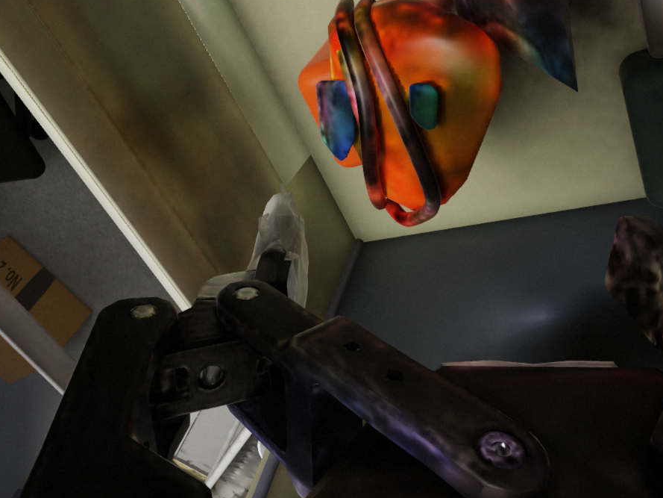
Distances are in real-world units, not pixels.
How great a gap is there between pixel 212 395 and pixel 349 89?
0.147 m

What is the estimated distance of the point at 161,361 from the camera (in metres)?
0.107

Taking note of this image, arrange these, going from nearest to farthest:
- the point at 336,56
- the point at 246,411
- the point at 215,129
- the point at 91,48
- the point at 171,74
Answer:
the point at 246,411
the point at 336,56
the point at 91,48
the point at 171,74
the point at 215,129

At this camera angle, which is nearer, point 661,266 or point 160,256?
point 661,266

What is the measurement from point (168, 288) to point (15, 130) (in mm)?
1267

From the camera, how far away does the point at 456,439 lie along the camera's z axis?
7.4 cm

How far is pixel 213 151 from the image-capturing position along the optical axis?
0.323 m

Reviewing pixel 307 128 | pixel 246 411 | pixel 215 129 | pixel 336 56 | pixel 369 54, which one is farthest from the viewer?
pixel 307 128

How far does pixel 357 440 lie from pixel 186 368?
0.126ft

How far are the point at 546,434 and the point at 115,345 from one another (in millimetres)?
68

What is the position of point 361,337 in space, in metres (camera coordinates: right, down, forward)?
(0.005, 0.014, 0.094)

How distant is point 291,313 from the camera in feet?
0.350

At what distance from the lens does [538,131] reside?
0.359 m

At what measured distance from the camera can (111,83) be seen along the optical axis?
0.877 ft

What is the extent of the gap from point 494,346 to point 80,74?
0.243 meters

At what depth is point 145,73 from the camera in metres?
0.287

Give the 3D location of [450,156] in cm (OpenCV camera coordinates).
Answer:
(4.7, -3.7, 23.3)

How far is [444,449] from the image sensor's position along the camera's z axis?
0.073m

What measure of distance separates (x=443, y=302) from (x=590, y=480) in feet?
0.950

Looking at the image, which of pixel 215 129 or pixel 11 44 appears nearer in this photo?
pixel 11 44

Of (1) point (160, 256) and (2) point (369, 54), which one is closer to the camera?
(2) point (369, 54)

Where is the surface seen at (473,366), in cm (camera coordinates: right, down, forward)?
(2.4, 2.0, 9.9)

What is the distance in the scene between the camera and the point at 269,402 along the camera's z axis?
11.9 cm
